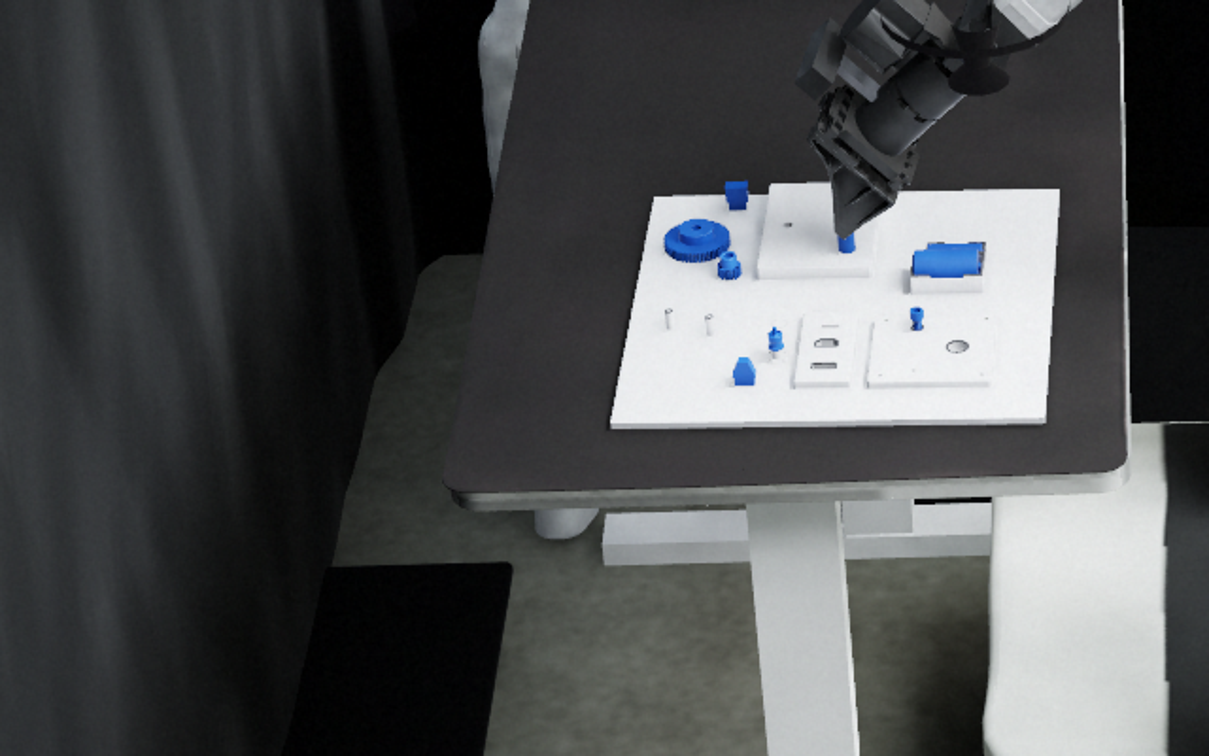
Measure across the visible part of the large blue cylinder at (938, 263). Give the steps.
True size ≈ 6.0 cm
Endpoints: (914, 263), (980, 263)
Size in the image = 980 − 914 = 66 px
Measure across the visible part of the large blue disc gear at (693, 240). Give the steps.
True size ≈ 6.3 cm
Endpoints: (663, 240), (731, 240)
Size in the image = 731 − 663 = 68 px
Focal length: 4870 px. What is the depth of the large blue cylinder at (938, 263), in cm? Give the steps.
Distance = focal length × true size ÷ size in the image = 4870 × 6.0 ÷ 66 = 442.7 cm
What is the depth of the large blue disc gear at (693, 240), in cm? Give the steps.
Distance = focal length × true size ÷ size in the image = 4870 × 6.3 ÷ 68 = 451.2 cm
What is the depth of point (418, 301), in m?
6.167
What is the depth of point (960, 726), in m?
5.335
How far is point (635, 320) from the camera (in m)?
4.453
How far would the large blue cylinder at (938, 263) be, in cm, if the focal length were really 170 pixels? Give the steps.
Distance = focal length × true size ÷ size in the image = 170 × 6.0 ÷ 66 = 15.5 cm
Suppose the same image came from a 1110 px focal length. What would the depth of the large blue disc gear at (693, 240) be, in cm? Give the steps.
Distance = focal length × true size ÷ size in the image = 1110 × 6.3 ÷ 68 = 102.8 cm
